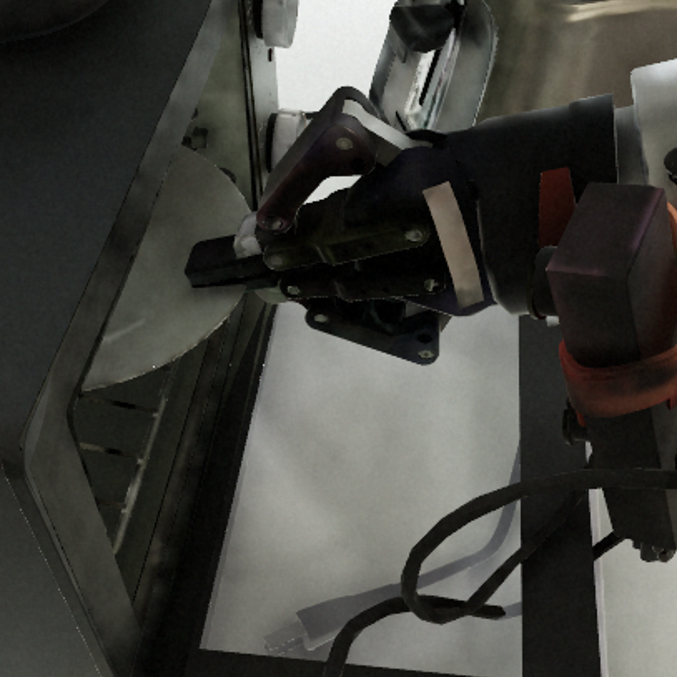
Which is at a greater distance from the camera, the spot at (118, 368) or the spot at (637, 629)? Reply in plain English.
The spot at (637, 629) is the more distant one.

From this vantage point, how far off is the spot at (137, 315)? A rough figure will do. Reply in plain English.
0.40 m, roughly.

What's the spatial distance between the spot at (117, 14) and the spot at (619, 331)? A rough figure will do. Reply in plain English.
It comes to 0.24 m.

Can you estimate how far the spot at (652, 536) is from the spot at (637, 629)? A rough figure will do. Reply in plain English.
Looks like 0.14 m.

